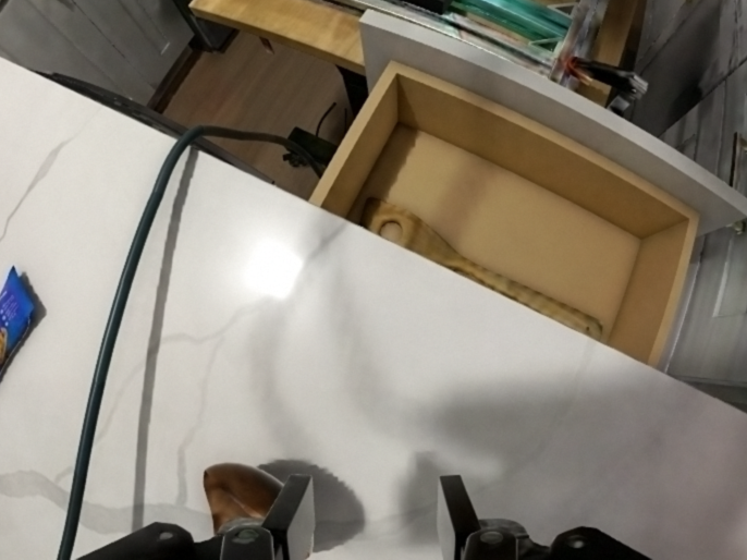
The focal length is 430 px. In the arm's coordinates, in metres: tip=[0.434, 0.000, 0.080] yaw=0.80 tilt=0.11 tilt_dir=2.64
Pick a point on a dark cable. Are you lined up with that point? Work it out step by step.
Dark cable: at (168, 171)
Where the gripper would land: (386, 428)
Gap right in the picture ≈ -0.139 m
Gap up in the picture ≈ 0.151 m
Picture right, in the arm's axes = (cos(yaw), sin(yaw)) = (cos(0.80), sin(0.80)) = (0.697, 0.717)
Picture up, in the arm's axes = (-sin(yaw), cos(yaw)) = (-0.717, 0.697)
Move = gap right × picture right + gap up × picture up = -0.139 × (0.697, 0.717) + 0.151 × (-0.717, 0.697) = (-0.205, 0.006) m
Target = tip + move = (0.434, 0.000) + (-0.205, 0.006) = (0.229, 0.006) m
Distance to move = √((-0.205)² + 0.006²) = 0.205 m
Lined up (within 0.02 m)? 0.205 ≥ 0.02, so no
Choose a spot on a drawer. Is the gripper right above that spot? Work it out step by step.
Drawer: at (462, 128)
Where the gripper would land: (386, 428)
Gap right in the picture ≈ 0.073 m
Gap up in the picture ≈ 0.265 m
Picture right, in the arm's axes = (cos(yaw), sin(yaw)) = (cos(0.80), sin(0.80)) = (0.697, 0.717)
Picture up, in the arm's axes = (-sin(yaw), cos(yaw)) = (-0.717, 0.697)
Move = gap right × picture right + gap up × picture up = 0.073 × (0.697, 0.717) + 0.265 × (-0.717, 0.697) = (-0.139, 0.237) m
Target = tip + move = (0.434, 0.000) + (-0.139, 0.237) = (0.295, 0.237) m
Distance to move = √((-0.139)² + 0.237²) = 0.275 m
Lined up (within 0.02 m)? 0.275 ≥ 0.02, so no
